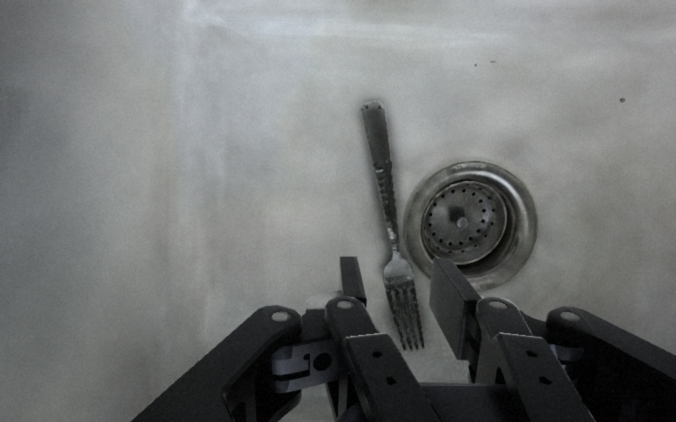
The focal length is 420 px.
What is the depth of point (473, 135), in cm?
35.0
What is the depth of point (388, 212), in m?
0.34
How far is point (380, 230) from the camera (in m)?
0.35
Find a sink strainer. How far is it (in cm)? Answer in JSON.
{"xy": [471, 225], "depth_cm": 39.5}
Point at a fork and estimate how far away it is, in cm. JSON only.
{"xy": [378, 131], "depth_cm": 34.0}
